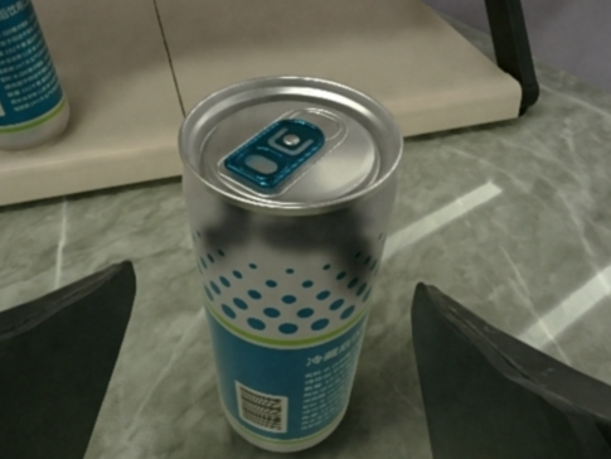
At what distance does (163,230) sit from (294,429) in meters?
0.145

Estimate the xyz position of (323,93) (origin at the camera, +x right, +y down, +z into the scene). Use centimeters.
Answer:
(0.5, -3.6, 13.2)

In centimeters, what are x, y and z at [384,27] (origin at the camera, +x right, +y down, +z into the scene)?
(6.4, -16.5, 40.2)

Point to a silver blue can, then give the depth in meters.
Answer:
(268, 267), 0.108 meters

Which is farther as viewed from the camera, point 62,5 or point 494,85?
point 62,5

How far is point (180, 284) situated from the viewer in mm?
249

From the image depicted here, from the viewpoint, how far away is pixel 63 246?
0.862 feet

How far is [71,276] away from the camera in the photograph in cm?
24.9

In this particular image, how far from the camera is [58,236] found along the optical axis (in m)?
0.268

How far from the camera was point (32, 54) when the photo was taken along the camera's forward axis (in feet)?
0.805

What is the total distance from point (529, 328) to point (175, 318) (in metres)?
0.170

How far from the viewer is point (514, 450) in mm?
78

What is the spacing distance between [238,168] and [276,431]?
10.7 centimetres

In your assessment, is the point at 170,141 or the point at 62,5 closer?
the point at 170,141

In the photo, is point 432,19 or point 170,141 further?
point 432,19

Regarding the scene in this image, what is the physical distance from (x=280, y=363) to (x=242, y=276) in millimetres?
37

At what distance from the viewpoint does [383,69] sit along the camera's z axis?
354 mm

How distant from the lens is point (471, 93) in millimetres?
336
